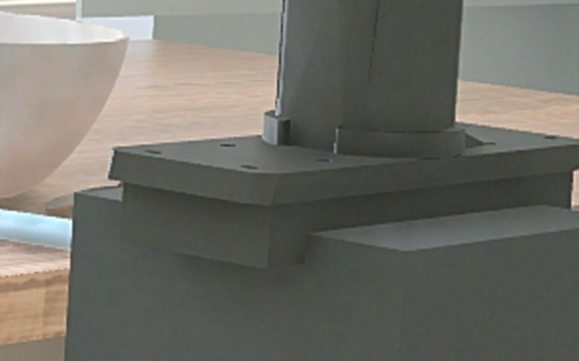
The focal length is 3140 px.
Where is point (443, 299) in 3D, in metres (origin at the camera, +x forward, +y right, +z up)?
(1.014, 0.050, -0.038)

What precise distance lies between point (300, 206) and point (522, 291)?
0.089 m

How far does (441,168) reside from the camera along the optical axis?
1.065 meters

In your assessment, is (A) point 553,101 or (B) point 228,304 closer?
(B) point 228,304

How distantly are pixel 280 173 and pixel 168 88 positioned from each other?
1192mm

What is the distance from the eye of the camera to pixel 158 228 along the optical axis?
1.029 m

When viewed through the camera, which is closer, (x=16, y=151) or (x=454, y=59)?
(x=454, y=59)

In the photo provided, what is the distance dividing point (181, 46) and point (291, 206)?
4.986ft

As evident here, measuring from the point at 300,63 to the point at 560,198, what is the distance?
127 millimetres

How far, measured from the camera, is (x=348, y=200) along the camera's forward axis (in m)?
1.033

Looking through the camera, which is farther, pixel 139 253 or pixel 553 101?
pixel 553 101

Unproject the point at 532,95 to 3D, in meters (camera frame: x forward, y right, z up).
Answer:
(2.305, 0.178, 0.062)

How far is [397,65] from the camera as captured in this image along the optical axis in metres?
1.055

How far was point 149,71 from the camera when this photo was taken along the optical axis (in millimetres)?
2296

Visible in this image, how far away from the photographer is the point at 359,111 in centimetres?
105.5

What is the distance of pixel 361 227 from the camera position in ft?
3.413

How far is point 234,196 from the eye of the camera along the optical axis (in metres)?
0.996
